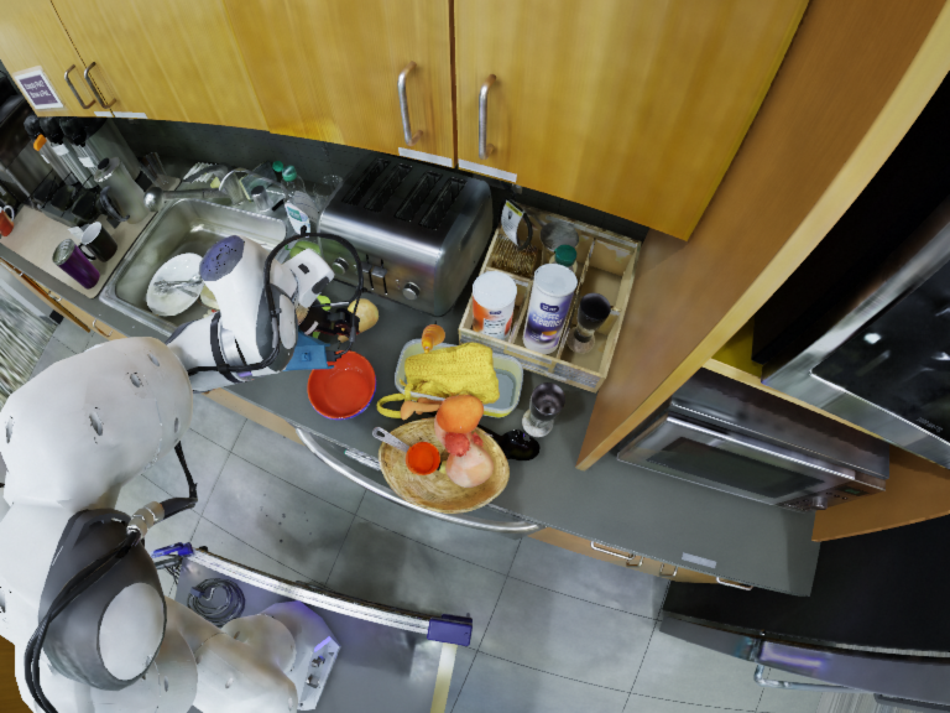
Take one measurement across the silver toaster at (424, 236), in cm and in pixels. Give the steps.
Actual span ≈ 34.5 cm
Edge pixels: (326, 200), (480, 257)
Span in the image = √((480 - 326)² + (257 - 200)²) = 164 px
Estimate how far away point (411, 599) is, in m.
1.506
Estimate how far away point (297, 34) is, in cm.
42.4
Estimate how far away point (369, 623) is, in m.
0.747
